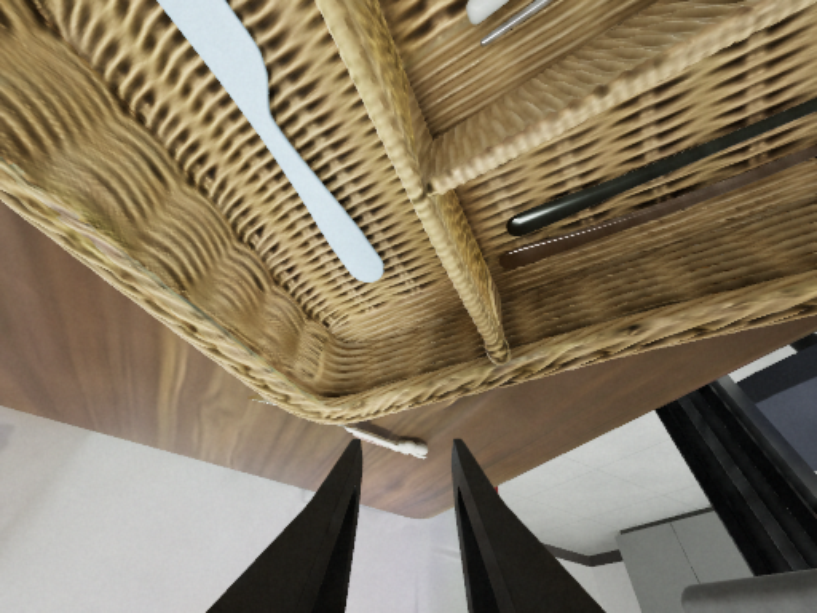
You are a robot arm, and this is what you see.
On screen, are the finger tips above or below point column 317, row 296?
Below.
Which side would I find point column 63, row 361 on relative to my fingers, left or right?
Left.
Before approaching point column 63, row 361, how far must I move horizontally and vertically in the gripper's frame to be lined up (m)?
0.312 m left / 0.070 m down.
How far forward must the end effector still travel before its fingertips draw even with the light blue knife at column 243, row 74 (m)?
About 0.073 m.
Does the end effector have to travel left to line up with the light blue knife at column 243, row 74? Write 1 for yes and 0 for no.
1
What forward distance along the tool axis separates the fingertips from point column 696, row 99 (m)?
About 0.065 m.
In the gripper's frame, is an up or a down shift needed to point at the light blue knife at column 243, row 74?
Up.
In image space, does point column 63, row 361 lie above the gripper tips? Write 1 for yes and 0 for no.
1.
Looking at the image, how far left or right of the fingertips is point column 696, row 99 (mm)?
114 mm right.
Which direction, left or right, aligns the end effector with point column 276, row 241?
Left.
